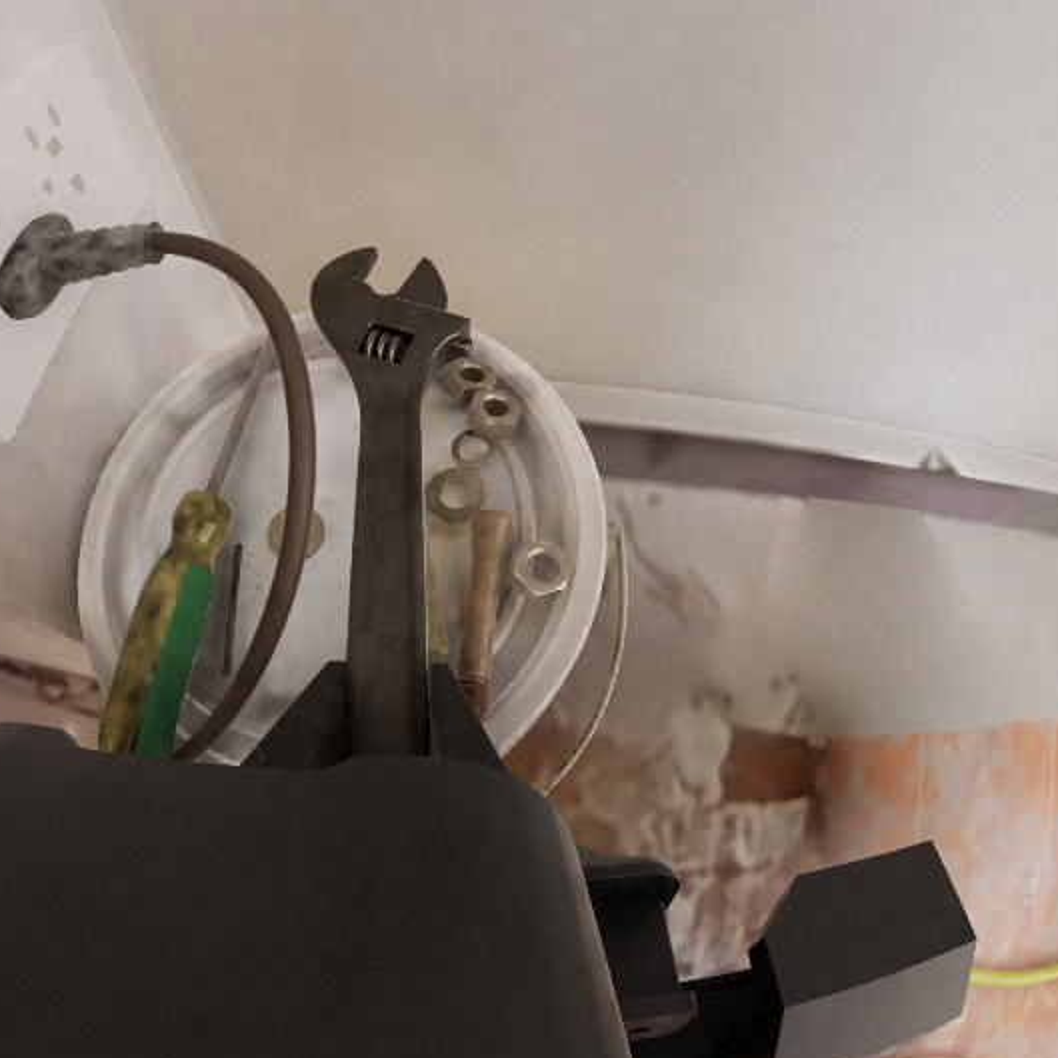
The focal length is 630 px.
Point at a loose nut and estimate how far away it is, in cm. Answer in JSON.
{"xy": [529, 549], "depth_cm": 18.0}
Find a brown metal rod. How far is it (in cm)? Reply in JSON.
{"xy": [489, 523], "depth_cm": 18.0}
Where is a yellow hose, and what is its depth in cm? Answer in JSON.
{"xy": [977, 973], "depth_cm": 24.8}
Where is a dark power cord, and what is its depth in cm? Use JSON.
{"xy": [55, 253], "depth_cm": 13.6}
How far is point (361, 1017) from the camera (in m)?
0.017
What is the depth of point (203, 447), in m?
0.214
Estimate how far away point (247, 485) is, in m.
0.207
